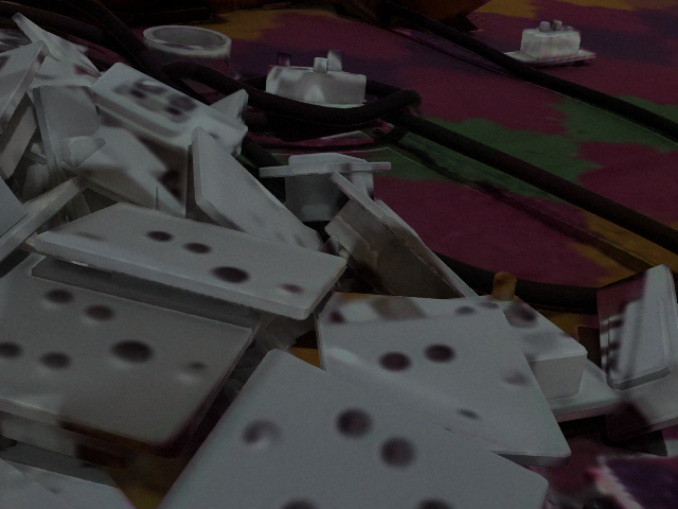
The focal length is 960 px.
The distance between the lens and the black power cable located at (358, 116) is 38.3 cm.
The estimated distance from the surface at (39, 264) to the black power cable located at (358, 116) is 20.4 cm.
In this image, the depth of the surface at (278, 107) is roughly 36.8 cm.
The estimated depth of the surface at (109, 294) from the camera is 19.4 cm.
